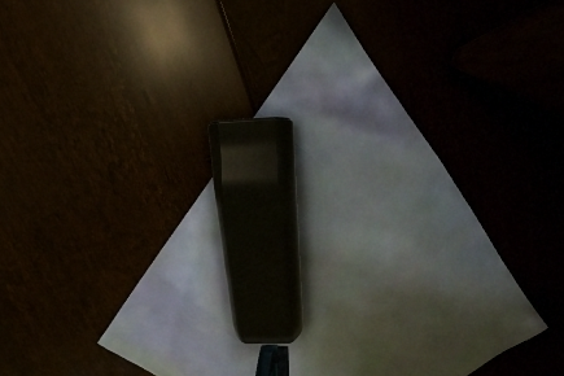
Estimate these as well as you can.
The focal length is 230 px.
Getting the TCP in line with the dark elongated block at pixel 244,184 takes 21 mm to the left and 67 mm up.
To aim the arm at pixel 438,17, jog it 100 mm to the right and 168 mm up.
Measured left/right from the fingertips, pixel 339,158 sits 40 mm to the right.
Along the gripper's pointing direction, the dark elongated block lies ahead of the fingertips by 55 mm.
